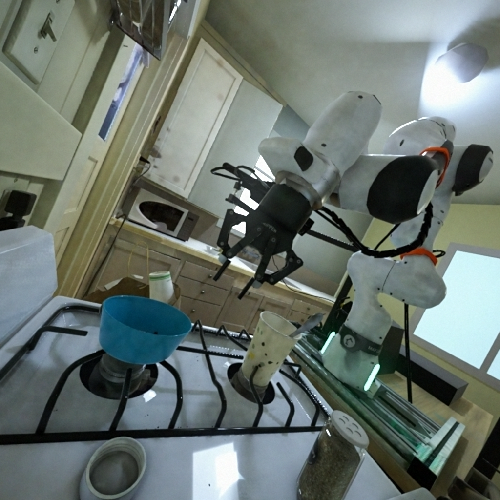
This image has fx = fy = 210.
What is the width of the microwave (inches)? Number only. 9.9
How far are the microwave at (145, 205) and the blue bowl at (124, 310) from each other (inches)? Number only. 53.7
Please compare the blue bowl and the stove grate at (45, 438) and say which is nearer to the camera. stove grate
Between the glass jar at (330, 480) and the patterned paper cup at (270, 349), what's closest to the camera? glass jar
